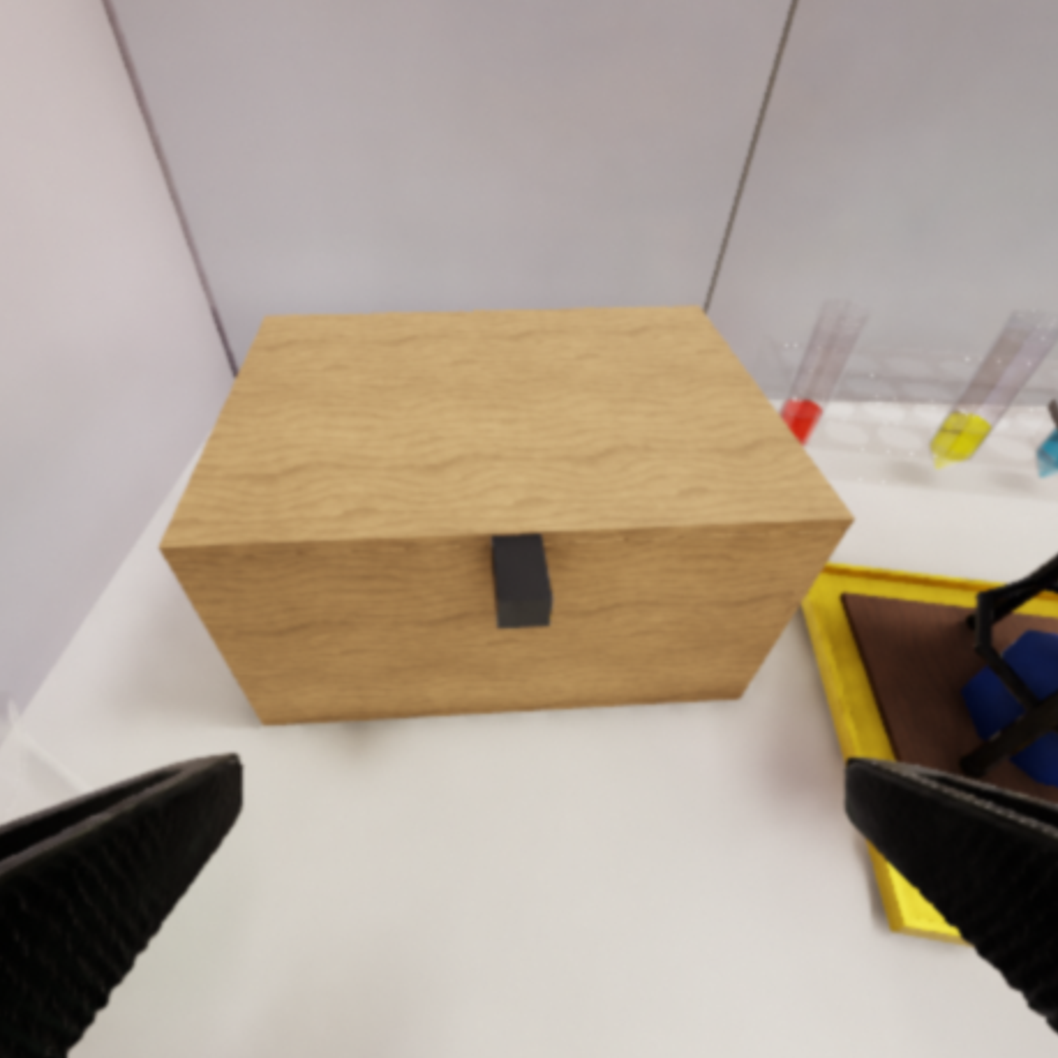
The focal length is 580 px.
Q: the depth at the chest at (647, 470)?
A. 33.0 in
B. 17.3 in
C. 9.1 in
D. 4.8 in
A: C
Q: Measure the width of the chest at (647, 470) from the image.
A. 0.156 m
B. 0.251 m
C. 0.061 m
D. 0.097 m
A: B
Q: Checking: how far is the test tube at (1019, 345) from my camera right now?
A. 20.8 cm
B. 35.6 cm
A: B
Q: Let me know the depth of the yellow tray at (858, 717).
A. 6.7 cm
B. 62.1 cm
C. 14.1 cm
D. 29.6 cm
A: D
